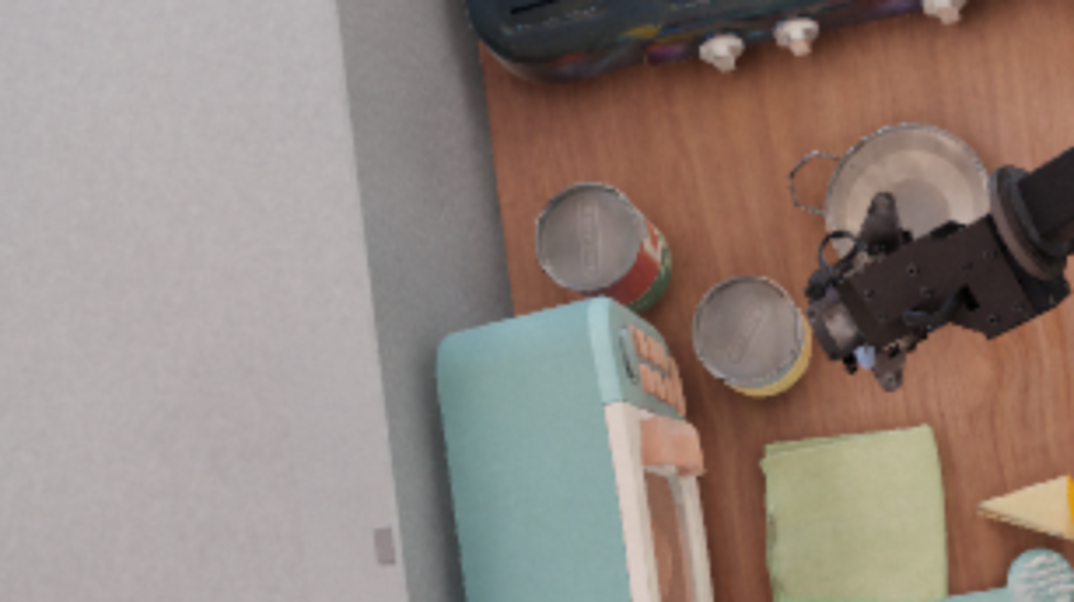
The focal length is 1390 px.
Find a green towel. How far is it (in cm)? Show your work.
Position in the image: (848, 505)
Edge pixels: (766, 526), (944, 513)
Apparent size = √((944 − 766)² + (526 − 513)²) = 178 px
Physical size ≈ 10.8 cm
Distance from the camera = focal length × physical size / apparent size = 1390 × 10.8 / 178 = 84.3 cm
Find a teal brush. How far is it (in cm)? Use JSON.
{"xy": [1047, 589], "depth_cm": 80.9}
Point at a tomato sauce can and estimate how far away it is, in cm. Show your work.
Position in the image: (596, 239)
Edge pixels: (549, 200), (653, 303)
Apparent size = √((653 − 549)² + (303 − 200)²) = 146 px
Physical size ≈ 9.5 cm
Distance from the camera = focal length × physical size / apparent size = 1390 × 9.5 / 146 = 90.4 cm
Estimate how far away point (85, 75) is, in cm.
176.4
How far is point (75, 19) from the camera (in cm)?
177.2
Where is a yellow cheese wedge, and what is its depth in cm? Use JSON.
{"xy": [1054, 498], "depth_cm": 80.0}
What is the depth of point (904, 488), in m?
0.847
